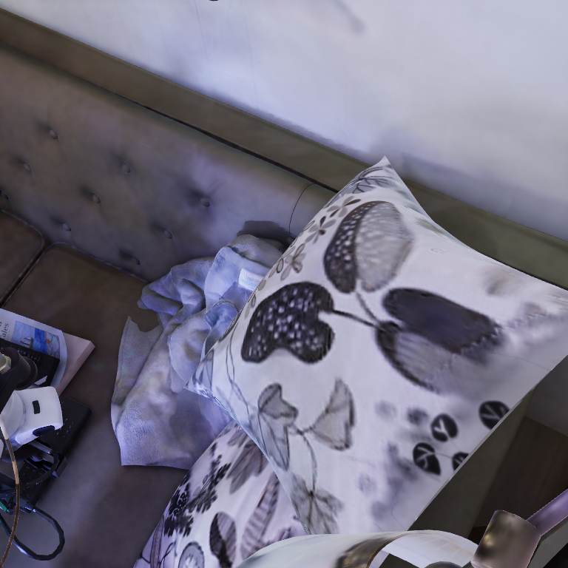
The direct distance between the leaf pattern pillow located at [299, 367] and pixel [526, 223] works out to 47 cm.
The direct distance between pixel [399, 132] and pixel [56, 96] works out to 60 cm.
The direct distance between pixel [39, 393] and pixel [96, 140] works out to 45 cm.
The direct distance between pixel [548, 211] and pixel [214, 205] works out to 53 cm.
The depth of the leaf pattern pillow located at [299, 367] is 104 cm.
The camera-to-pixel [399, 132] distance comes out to 126 cm.
